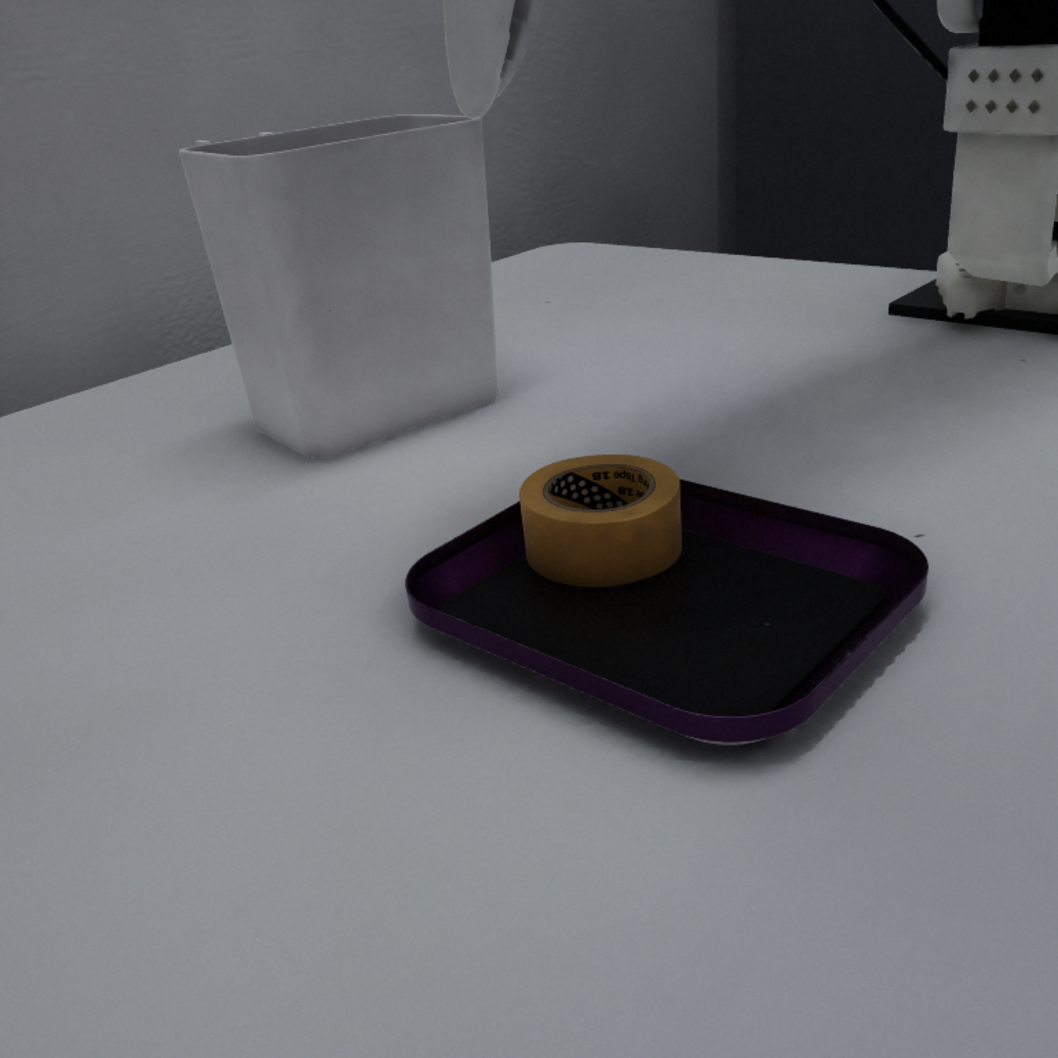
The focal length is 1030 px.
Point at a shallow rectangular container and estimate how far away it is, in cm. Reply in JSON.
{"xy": [689, 667], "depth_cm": 22.3}
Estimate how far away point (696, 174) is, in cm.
86.4
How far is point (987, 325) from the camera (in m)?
0.424
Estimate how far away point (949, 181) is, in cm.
75.2
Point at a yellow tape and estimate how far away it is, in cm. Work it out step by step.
Position in the image: (599, 507)
Edges: (522, 523), (680, 518)
Size in pixels = √((680 - 522)² + (523 - 518)²) = 158 px
Real size ≈ 4.0 cm
Distance = focal length × real size / size in pixels = 1030 × 4.0 / 158 = 26.1 cm
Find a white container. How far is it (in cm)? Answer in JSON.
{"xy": [334, 252], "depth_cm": 33.4}
